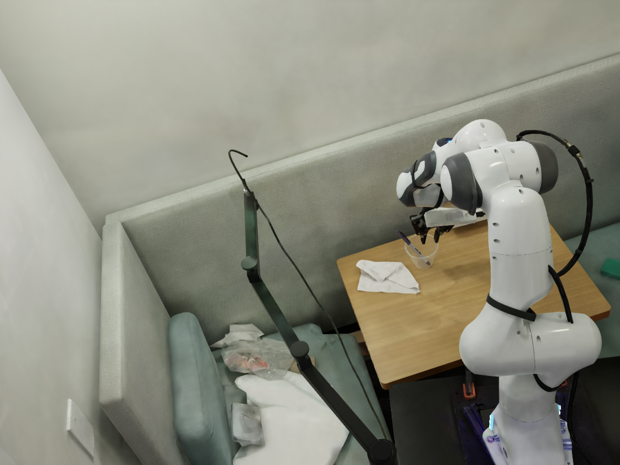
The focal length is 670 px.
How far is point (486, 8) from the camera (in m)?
1.85
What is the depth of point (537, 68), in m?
2.01
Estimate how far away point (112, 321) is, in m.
1.65
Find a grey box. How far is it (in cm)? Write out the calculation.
Pixel: (241, 418)
Endpoints: (244, 404), (249, 445)
Size in pixels = √((249 − 244)² + (445 − 404)²) = 41 px
Real size ≈ 12.1 cm
Depth = focal length × real size / size in pixels = 670 × 12.1 / 41 = 197.7 cm
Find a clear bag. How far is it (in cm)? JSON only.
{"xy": [241, 340], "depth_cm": 225.8}
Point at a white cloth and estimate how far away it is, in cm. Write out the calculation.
Pixel: (387, 282)
Endpoints: (360, 275), (414, 278)
Size in pixels = √((414 − 360)² + (278 − 275)²) = 54 px
Real size ≈ 16.3 cm
Depth = focal length × real size / size in pixels = 670 × 16.3 / 54 = 202.2 cm
